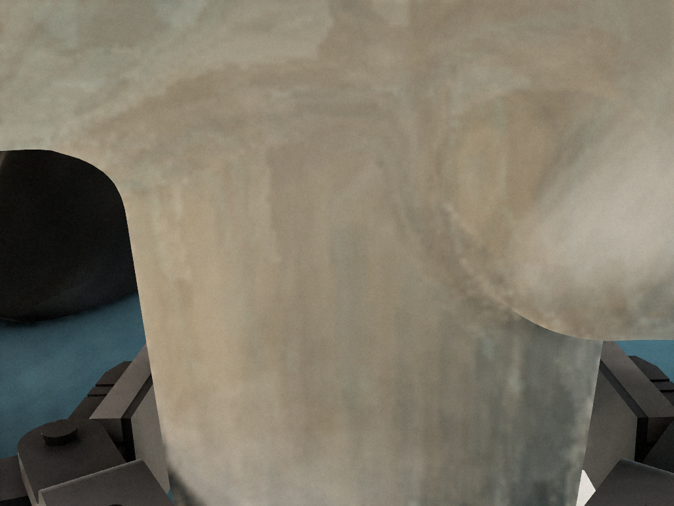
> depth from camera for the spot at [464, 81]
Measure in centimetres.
6.4 centimeters
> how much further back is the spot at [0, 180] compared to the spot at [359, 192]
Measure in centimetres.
28.0 centimeters
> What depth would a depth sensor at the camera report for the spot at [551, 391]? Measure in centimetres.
9.6 centimeters
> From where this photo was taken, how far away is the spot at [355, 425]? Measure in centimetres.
9.0 centimeters
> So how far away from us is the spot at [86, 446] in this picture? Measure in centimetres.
10.6 centimeters
